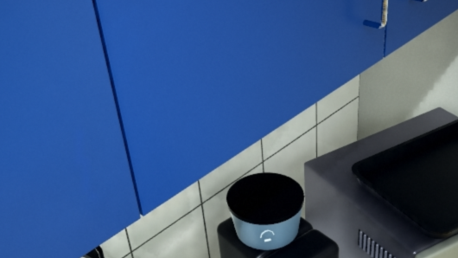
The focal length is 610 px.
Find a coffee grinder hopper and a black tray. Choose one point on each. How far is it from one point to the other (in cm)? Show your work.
Coffee grinder hopper: at (270, 196), depth ≈ 113.0 cm
Black tray: at (447, 195), depth ≈ 117.6 cm
Difference across the image ≈ 34.9 cm
Depth difference = 117.6 - 113.0 = 4.6 cm
Distance = √(difference across the image² + depth difference²) = √(34.9² + 4.6²) = 35.2 cm
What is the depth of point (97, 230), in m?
0.67
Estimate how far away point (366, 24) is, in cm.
85.6
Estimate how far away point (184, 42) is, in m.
0.65
